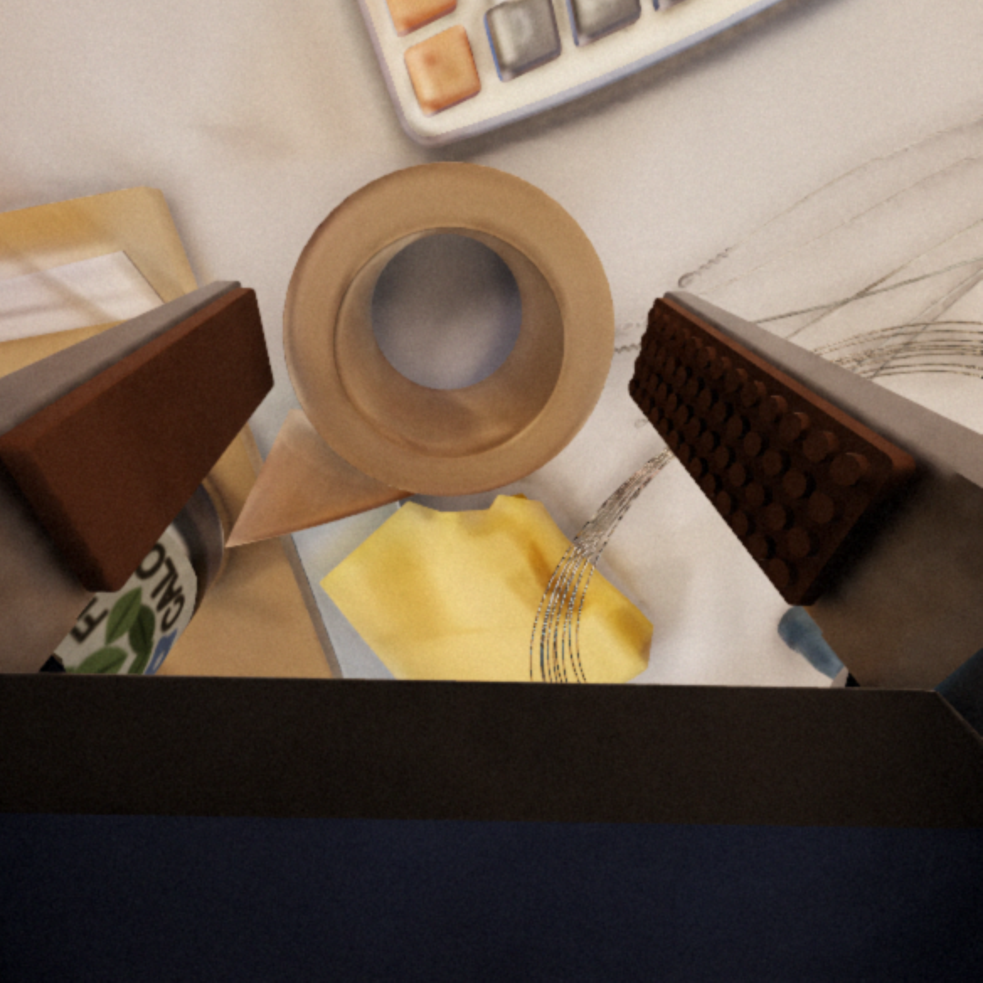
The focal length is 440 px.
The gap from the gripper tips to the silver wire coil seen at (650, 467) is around 77 mm.
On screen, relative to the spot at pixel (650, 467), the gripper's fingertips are higher.
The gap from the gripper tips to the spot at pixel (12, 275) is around 118 mm.
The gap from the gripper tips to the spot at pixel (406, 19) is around 62 mm.
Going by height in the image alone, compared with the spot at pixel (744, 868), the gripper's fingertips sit higher.
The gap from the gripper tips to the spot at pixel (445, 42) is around 58 mm.
